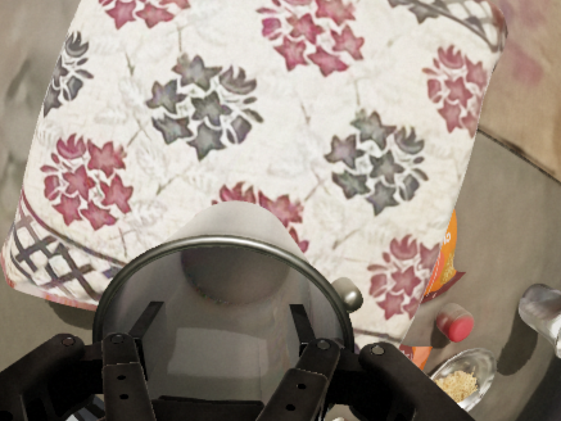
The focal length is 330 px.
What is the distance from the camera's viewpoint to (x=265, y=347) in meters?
0.201

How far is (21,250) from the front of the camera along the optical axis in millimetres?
278

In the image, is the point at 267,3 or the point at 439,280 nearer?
the point at 267,3

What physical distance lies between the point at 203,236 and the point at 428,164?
0.271 metres

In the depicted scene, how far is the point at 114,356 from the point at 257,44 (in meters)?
0.275

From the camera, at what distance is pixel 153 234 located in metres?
0.293

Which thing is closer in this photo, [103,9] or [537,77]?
[103,9]

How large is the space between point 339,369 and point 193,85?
261 mm

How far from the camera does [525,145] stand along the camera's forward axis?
0.466m

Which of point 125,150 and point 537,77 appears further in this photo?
point 537,77

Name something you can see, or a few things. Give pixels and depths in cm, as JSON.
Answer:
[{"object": "large steel tumbler", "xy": [548, 317], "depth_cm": 42.7}, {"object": "steel snack plate", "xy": [483, 367], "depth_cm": 52.6}]

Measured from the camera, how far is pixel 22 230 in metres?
0.276

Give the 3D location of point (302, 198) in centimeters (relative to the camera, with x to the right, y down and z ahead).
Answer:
(2.0, -1.1, 30.0)

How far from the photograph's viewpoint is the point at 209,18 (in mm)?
268

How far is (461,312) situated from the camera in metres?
0.458

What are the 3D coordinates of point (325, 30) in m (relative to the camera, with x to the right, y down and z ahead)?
(0.047, -0.169, 0.279)

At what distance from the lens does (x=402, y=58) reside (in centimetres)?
28.9

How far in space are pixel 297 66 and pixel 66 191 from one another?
0.256 metres
